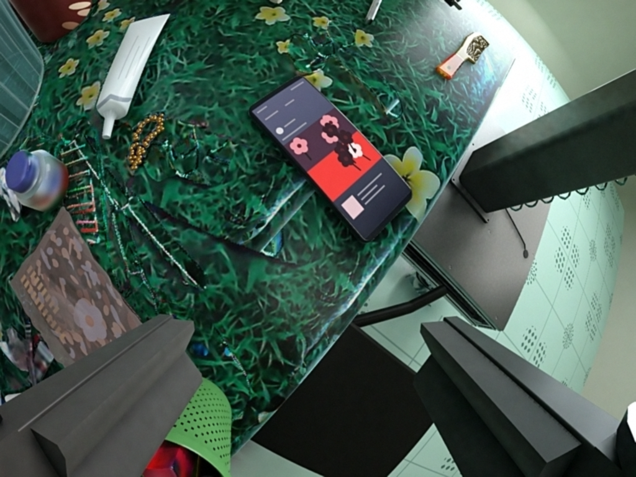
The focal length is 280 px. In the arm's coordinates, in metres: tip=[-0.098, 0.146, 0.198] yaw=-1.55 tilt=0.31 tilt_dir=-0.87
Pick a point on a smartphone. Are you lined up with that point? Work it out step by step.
Smartphone: pixel (286, 110)
Going straight down, the gripper lands at: (269, 298)
Offset right in the picture ≈ 0.009 m
Offset up in the picture ≈ 0.167 m
Picture right, in the arm's axes = (cos(yaw), sin(yaw)) = (cos(-1.55), sin(-1.55)) = (0.021, -1.000)
Picture up, in the arm's axes = (-sin(yaw), cos(yaw)) = (1.000, 0.021)
Move = offset right * picture right + offset up * picture up = 0.009 * (0.021, -1.000) + 0.167 * (1.000, 0.021) = (0.167, -0.005) m
Target = tip + move = (-0.098, 0.146) + (0.167, -0.005) = (0.069, 0.141) m
Length of the move = sqrt(0.167^2 + (-0.005)^2) = 0.167 m
Lined up (within 0.02 m)? 0.167 >= 0.02, so no
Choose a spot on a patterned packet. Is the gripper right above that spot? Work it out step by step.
Patterned packet: pixel (82, 294)
Going straight down, the gripper lands at: (269, 298)
Offset right in the picture ≈ -0.168 m
Offset up in the picture ≈ -0.003 m
Picture right, in the arm's axes = (cos(yaw), sin(yaw)) = (cos(-1.55), sin(-1.55)) = (0.021, -1.000)
Picture up, in the arm's axes = (-sin(yaw), cos(yaw)) = (1.000, 0.021)
Move = offset right * picture right + offset up * picture up = -0.168 * (0.021, -1.000) + (-0.003) * (1.000, 0.021) = (-0.007, 0.168) m
Target = tip + move = (-0.098, 0.146) + (-0.007, 0.168) = (-0.105, 0.314) m
Length of the move = sqrt((-0.007)^2 + 0.168^2) = 0.168 m
Lined up (within 0.02 m)? 0.168 >= 0.02, so no
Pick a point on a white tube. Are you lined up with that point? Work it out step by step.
White tube: pixel (124, 90)
Going straight down, the gripper lands at: (269, 298)
Offset right in the picture ≈ -0.144 m
Offset up in the picture ≈ 0.177 m
Picture right, in the arm's axes = (cos(yaw), sin(yaw)) = (cos(-1.55), sin(-1.55)) = (0.021, -1.000)
Picture up, in the arm's axes = (-sin(yaw), cos(yaw)) = (1.000, 0.021)
Move = offset right * picture right + offset up * picture up = -0.144 * (0.021, -1.000) + 0.177 * (1.000, 0.021) = (0.174, 0.148) m
Target = tip + move = (-0.098, 0.146) + (0.174, 0.148) = (0.076, 0.294) m
Length of the move = sqrt(0.174^2 + 0.148^2) = 0.228 m
Lined up (within 0.02 m)? 0.228 >= 0.02, so no
